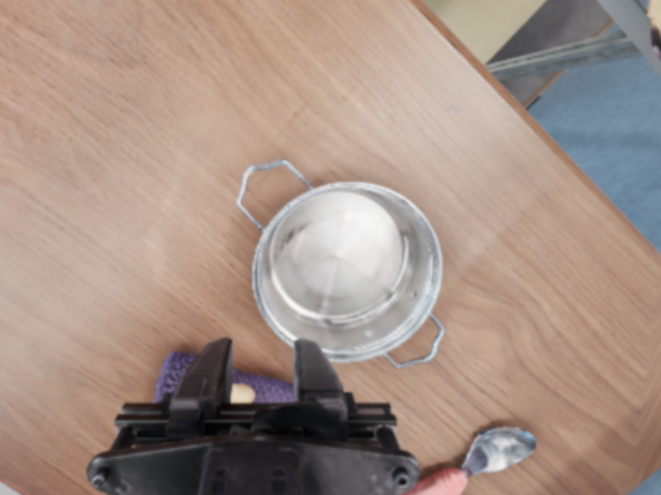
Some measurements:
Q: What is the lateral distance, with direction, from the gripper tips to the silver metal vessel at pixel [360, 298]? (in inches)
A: right by 2.3 in
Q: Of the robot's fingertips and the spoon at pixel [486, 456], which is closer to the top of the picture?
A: the robot's fingertips
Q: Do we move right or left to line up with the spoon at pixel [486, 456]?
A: right
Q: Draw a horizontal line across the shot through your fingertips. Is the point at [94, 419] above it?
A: nope
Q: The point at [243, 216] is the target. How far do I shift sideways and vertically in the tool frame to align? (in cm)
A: left by 1.3 cm, up by 5.8 cm
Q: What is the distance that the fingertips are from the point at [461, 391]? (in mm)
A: roughly 154 mm
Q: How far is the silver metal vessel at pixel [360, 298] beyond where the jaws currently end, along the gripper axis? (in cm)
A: roughly 5.6 cm
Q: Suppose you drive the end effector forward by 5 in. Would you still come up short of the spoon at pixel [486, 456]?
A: nope
